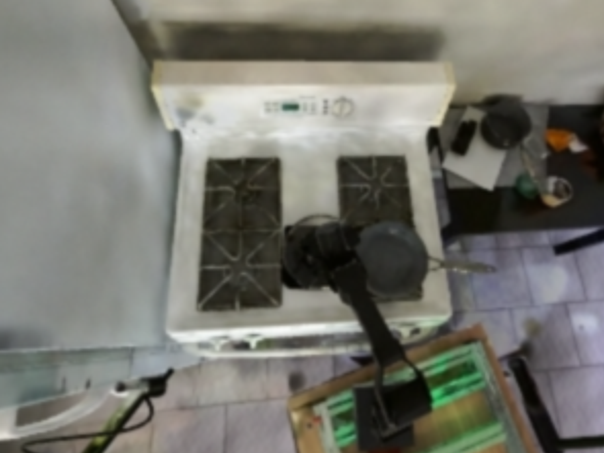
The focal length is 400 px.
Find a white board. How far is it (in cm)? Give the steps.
Pixel: (476, 158)
Endpoints: (454, 137), (503, 158)
Span in pixels = √((503 − 454)² + (158 − 137)²) = 53 px
Real span ≈ 20.6 cm
Distance = focal length × real span / span in pixels = 400 × 20.6 / 53 = 155.5 cm
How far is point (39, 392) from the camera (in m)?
0.570
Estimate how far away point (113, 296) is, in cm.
80.1
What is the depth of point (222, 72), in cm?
98.4
